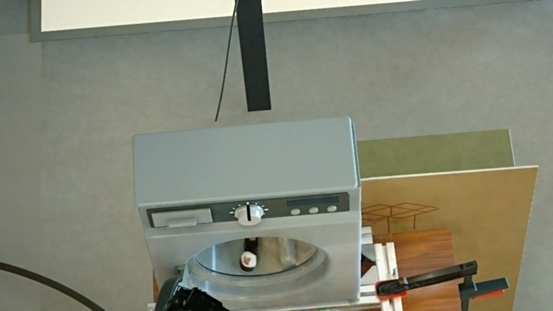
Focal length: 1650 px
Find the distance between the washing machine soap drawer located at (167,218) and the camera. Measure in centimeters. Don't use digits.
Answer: two hundred eighty-seven centimetres
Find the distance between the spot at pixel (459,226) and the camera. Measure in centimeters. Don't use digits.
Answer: three hundred forty centimetres
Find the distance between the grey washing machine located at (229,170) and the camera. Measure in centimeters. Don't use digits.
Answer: two hundred eighty-five centimetres
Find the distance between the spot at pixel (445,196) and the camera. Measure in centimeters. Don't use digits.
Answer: three hundred twenty-eight centimetres
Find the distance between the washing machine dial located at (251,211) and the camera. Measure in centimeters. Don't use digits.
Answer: two hundred eighty-five centimetres
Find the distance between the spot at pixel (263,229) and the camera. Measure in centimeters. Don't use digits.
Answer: two hundred ninety-one centimetres
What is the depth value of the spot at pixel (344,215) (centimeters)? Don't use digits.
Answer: two hundred ninety-one centimetres
